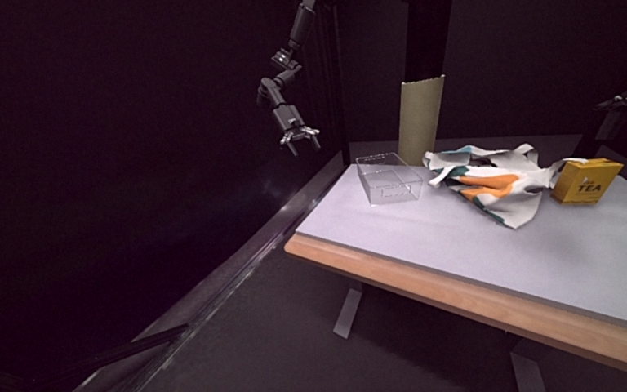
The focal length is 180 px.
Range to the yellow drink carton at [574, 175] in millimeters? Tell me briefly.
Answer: Around 426 mm.
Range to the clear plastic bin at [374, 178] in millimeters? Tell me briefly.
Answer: Around 748 mm.
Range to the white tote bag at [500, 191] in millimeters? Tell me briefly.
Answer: Around 451 mm.
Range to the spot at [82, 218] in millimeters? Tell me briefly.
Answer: Around 822 mm.
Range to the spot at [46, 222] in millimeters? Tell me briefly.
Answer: Around 748 mm.
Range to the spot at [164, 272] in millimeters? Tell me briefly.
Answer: Around 1115 mm.
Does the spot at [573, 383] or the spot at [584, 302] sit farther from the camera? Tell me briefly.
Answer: Looks like the spot at [573, 383].
